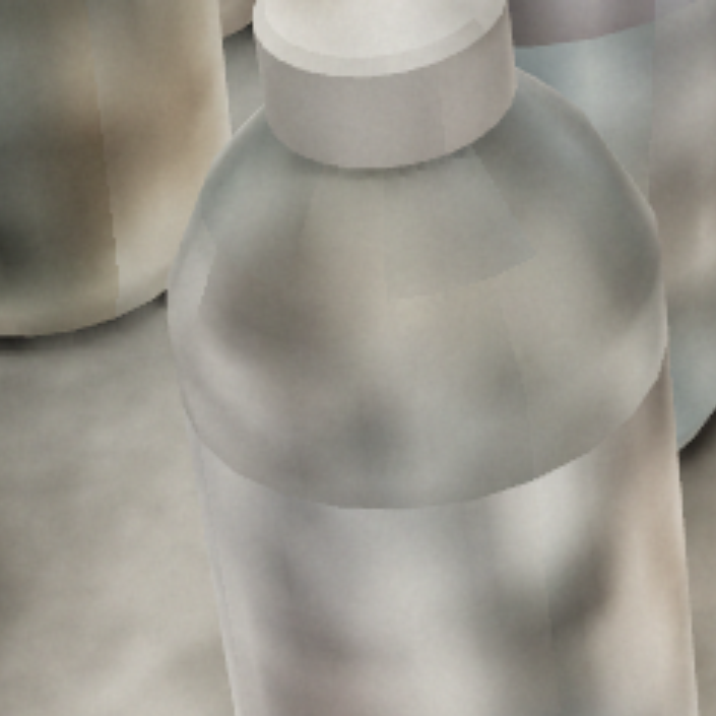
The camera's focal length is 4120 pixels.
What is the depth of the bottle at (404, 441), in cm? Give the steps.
Actual size: about 7.5 cm
Edge pixels: (192, 459), (676, 420)
Apparent size = sqrt((676 - 192)^2 + (459 - 420)^2) = 486 px
Depth = focal length * actual size / apparent size = 4120 * 7.5 / 486 = 63.6 cm
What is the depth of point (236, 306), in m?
0.614
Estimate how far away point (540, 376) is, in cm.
61.0
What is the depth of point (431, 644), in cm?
63.4
